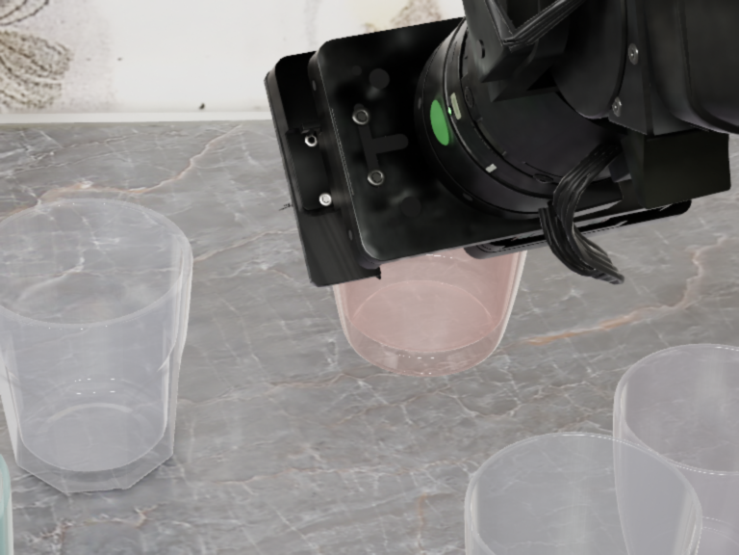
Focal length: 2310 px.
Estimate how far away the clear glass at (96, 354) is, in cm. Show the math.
Physical span ≈ 11.4 cm
Edge pixels: (96, 198), (96, 490)
Apparent span = 490 - 198 = 292 px
Distance from the camera = focal length * physical span / apparent span = 2310 * 11.4 / 292 = 90.2 cm
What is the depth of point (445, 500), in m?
0.904
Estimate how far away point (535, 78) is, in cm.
52.8
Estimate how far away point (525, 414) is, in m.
0.946
